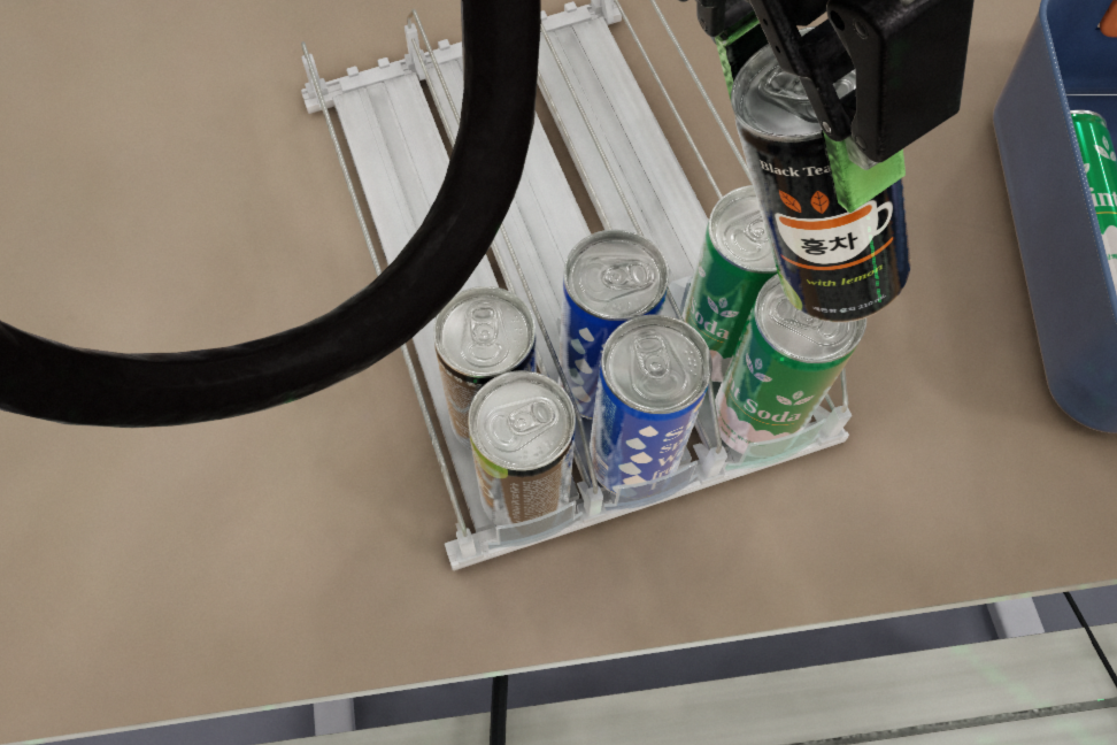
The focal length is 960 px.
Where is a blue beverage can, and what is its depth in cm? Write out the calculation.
Pixel: (654, 359)
Endpoints: (595, 399), (698, 411)
Size in pixels = √((698 - 595)² + (411 - 399)²) = 104 px
Actual size ≈ 5.2 cm
Distance from the camera = focal length × actual size / size in pixels = 960 × 5.2 / 104 = 48.0 cm
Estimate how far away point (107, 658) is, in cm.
56.5
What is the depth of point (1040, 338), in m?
0.591
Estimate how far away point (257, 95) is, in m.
0.736
